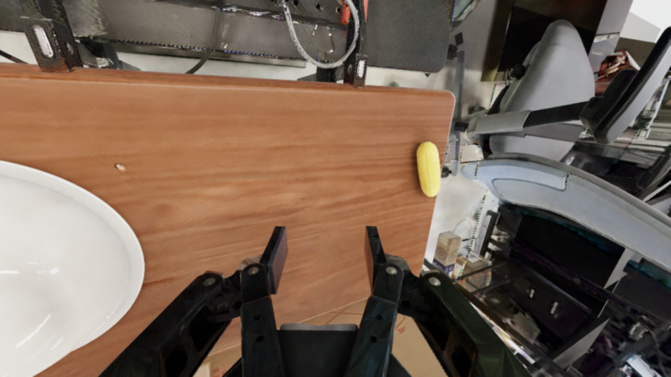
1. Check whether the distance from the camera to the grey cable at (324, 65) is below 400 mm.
Yep.
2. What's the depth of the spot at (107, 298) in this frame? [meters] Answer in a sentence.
Looking through the camera, the spot at (107, 298) is about 0.213 m away.
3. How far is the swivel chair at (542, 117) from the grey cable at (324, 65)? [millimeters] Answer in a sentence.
The real-world distance between the swivel chair at (542, 117) and the grey cable at (324, 65) is approximately 697 mm.
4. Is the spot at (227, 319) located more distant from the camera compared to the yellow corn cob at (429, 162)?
Nope.
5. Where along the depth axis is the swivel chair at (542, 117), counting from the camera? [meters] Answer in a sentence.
Relative to the camera, the swivel chair at (542, 117) sits at a depth of 0.654 m.
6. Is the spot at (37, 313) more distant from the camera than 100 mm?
Yep.
